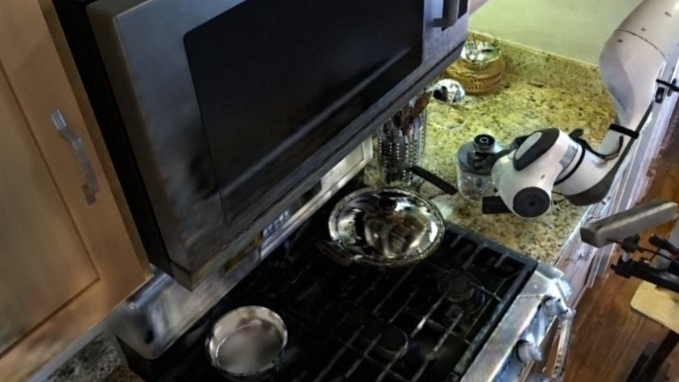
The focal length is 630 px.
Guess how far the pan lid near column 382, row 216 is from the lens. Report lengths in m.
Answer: About 1.47 m from the camera.
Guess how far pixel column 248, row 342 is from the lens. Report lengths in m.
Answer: About 1.35 m from the camera.
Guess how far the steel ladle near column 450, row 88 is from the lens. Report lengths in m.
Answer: About 1.66 m from the camera.
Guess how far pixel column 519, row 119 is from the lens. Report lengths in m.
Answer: About 1.94 m from the camera.
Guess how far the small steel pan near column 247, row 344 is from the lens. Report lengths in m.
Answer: About 1.34 m from the camera.
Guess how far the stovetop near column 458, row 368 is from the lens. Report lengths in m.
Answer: About 1.29 m from the camera.
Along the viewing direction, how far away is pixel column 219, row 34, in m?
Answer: Somewhere near 0.69 m.
